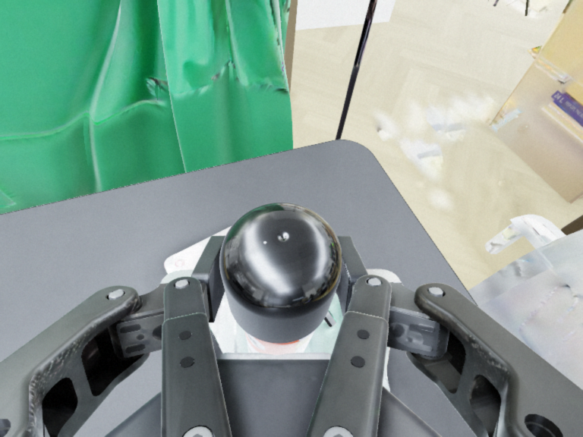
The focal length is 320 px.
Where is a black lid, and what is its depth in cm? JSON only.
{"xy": [272, 251], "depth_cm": 11.8}
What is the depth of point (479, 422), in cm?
8.3
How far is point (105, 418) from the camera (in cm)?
29.1
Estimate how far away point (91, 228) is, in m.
0.395
